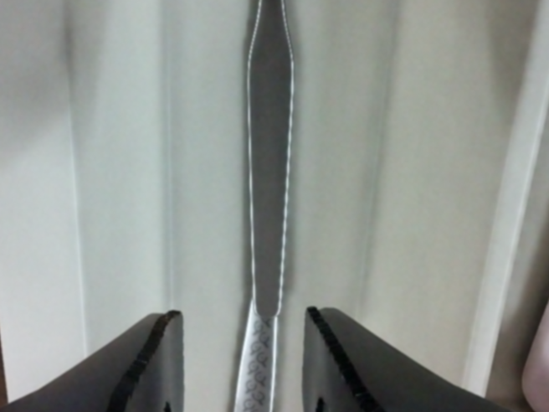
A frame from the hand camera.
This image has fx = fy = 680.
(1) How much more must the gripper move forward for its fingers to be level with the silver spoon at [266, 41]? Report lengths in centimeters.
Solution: Around 7 centimetres forward.
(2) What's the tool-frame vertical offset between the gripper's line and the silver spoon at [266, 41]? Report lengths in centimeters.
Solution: Go 3 centimetres up.
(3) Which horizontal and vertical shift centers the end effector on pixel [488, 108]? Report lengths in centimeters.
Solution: 4 centimetres to the right and 3 centimetres up, roughly.
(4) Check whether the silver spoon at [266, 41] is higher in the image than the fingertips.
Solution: Yes.
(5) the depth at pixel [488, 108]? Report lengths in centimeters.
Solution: The depth is 12 centimetres.
